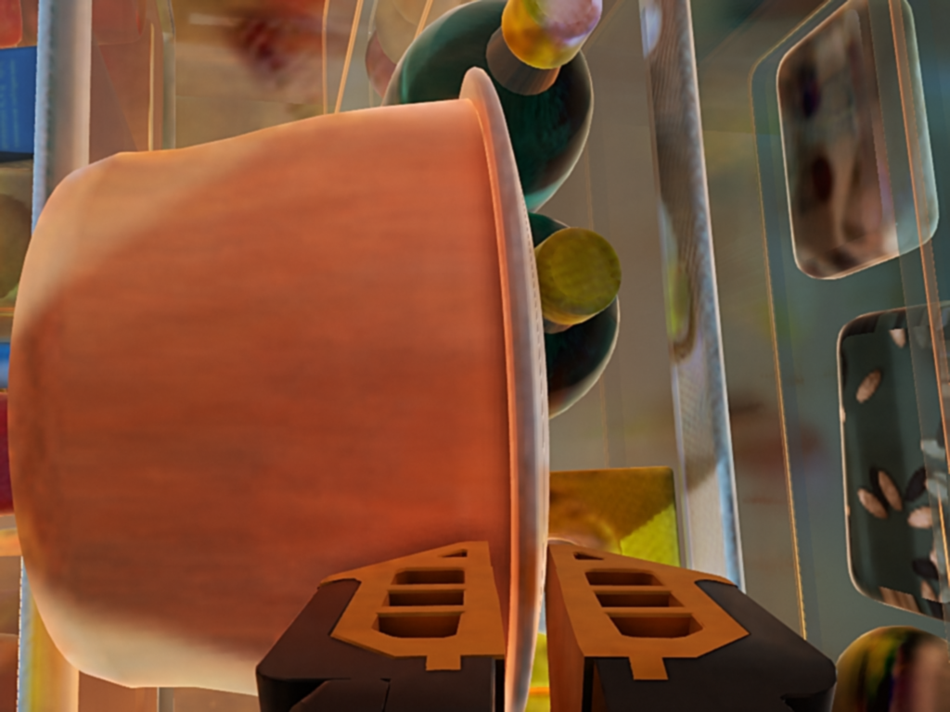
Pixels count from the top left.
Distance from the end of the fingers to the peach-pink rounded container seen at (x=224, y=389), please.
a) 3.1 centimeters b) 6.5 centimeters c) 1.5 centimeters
b
